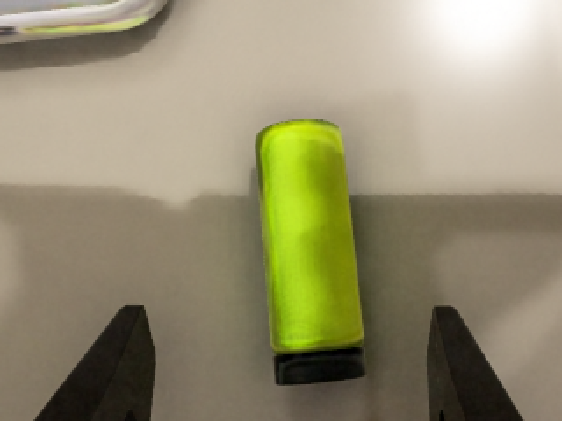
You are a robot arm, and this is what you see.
Before I go further, how long is the lime green cylinder? In metres, please.
0.048
How broad is the lime green cylinder? In metres, please.
0.017
How far into the scene is the lime green cylinder, counting from the camera? In metres, please.
0.142
